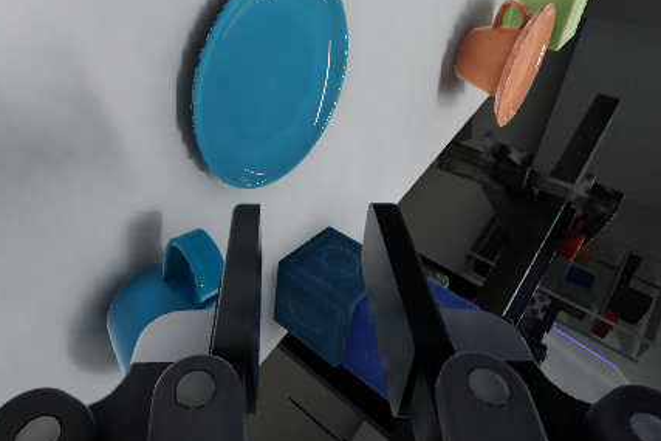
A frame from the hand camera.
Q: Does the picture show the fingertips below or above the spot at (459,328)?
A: above
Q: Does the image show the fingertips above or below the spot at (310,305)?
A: above
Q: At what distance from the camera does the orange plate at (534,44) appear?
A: 36.0 cm
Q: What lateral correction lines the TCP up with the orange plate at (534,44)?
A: right: 20.6 cm
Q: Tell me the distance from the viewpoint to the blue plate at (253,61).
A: 17.6 cm
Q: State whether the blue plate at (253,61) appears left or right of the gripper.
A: left
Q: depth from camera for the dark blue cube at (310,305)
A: 26.1 cm
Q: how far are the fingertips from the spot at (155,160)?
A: 8.5 cm
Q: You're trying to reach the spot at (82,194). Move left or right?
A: left
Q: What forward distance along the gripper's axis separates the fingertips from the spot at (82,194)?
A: 4.0 cm
